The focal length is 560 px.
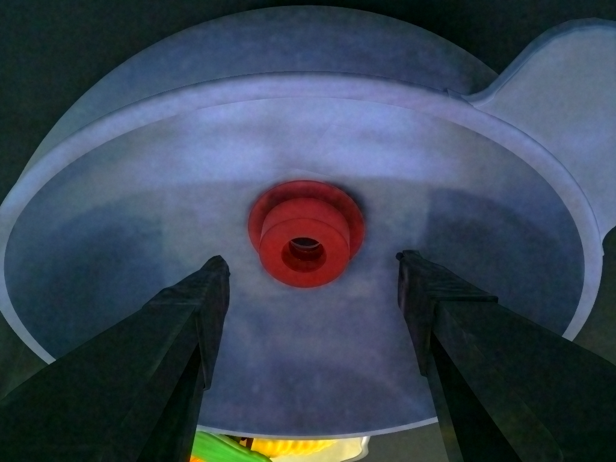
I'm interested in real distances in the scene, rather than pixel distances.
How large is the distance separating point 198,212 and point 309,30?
3.46 inches

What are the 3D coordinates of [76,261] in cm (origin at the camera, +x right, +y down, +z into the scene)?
(-5.7, 0.8, 13.8)

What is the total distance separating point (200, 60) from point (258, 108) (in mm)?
58

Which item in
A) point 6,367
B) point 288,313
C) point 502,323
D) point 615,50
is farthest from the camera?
point 6,367

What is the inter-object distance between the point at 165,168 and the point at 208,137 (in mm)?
15

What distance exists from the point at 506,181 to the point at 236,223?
7.7cm

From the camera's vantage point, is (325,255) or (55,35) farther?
(325,255)

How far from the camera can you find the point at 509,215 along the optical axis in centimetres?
13.6

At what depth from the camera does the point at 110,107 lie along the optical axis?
80 mm

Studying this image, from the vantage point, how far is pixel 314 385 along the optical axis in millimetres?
169

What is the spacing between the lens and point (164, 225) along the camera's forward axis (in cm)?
15.8

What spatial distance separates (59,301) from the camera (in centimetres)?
13.3

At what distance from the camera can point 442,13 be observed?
123mm

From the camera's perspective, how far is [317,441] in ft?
0.635

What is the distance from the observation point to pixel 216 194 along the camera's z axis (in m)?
0.159

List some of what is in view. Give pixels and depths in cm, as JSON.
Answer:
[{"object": "red toy nut", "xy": [299, 211], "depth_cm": 15.0}]

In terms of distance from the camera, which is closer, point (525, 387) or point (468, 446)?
point (525, 387)

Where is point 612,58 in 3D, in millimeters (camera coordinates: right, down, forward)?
(40, -23, 73)
